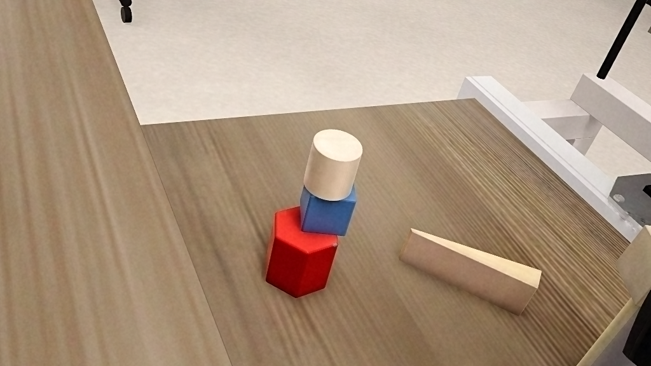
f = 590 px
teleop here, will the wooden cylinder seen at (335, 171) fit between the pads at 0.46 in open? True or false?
false

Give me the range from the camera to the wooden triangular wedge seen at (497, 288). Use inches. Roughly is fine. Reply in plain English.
The camera is 15 in from the wooden triangular wedge seen at (497, 288).

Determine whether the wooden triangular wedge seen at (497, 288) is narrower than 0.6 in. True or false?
false

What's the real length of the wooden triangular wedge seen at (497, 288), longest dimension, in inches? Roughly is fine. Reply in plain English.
Roughly 4 in at its longest.

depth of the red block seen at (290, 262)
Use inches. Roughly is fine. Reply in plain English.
Approximately 14 in.

